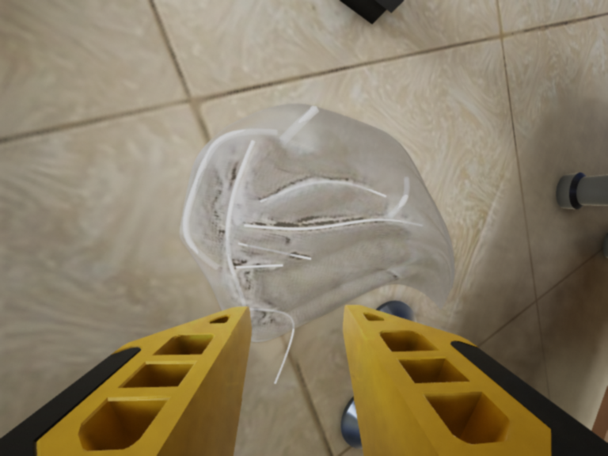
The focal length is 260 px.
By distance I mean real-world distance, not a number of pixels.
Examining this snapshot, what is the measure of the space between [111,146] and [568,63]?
44.7 centimetres

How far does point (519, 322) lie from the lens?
0.969 feet

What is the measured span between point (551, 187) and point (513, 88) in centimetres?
12.6

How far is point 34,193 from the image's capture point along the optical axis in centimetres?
12.8

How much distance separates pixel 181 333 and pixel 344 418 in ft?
0.647

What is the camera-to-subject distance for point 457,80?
0.226m

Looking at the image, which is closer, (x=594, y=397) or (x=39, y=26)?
(x=39, y=26)

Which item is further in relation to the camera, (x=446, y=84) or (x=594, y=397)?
(x=594, y=397)

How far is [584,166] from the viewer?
318 millimetres

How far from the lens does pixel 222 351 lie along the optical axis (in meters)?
0.062

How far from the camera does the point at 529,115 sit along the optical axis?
0.880 ft

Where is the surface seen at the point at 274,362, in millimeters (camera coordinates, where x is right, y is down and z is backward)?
(-21, 96, -185)

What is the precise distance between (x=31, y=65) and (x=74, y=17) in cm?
3.2

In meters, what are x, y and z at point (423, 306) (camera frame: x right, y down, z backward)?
(0.109, 0.072, -0.235)

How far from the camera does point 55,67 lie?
12.6 centimetres

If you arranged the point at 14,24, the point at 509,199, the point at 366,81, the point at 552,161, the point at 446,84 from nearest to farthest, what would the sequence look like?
the point at 14,24, the point at 366,81, the point at 446,84, the point at 509,199, the point at 552,161

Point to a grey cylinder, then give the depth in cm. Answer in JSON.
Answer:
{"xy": [579, 195], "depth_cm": 28.3}

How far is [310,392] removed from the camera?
198 millimetres
